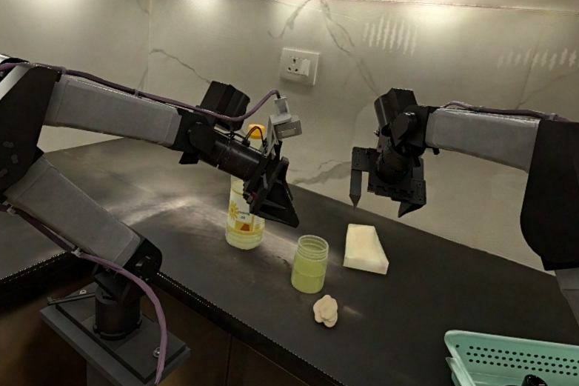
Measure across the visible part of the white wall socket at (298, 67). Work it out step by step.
Real span ~ 8.5 cm
Edges: (296, 80), (301, 51)
Span in pixels = sqrt((301 - 296)**2 + (80 - 51)**2) = 29 px
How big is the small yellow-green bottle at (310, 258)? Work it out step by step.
Real span ~ 10.4 cm
Edges: (305, 292), (314, 235)
Span in pixels = sqrt((314 - 305)**2 + (292 - 235)**2) = 58 px
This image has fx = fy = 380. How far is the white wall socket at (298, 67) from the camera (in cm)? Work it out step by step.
Depth = focal length * real span / span in pixels = 380 * 8.5 / 29 = 111.4 cm
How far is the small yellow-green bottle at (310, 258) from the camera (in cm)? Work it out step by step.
Depth = focal length * real span / span in pixels = 380 * 10.4 / 58 = 68.1 cm
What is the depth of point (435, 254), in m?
0.887
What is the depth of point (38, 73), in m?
0.349
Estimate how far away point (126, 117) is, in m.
0.457
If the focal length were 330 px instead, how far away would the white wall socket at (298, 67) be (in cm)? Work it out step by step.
Depth = focal length * real span / span in pixels = 330 * 8.5 / 29 = 96.7 cm
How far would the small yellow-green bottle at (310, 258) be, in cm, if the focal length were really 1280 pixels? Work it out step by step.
Depth = focal length * real span / span in pixels = 1280 * 10.4 / 58 = 229.5 cm
